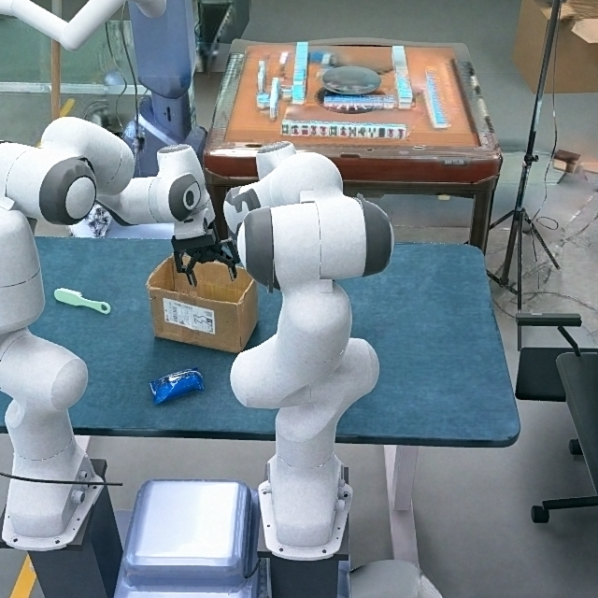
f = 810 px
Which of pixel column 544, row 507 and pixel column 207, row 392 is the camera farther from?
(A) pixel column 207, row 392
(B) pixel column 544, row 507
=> (B) pixel column 544, row 507
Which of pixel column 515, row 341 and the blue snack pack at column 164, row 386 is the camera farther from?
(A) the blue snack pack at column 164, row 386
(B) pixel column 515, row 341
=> (B) pixel column 515, row 341
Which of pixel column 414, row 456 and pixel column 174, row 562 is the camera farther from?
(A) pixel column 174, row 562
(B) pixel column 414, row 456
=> (B) pixel column 414, row 456
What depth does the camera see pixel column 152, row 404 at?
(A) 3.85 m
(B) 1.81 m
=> (B) 1.81 m
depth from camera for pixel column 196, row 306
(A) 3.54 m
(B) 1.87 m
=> (B) 1.87 m
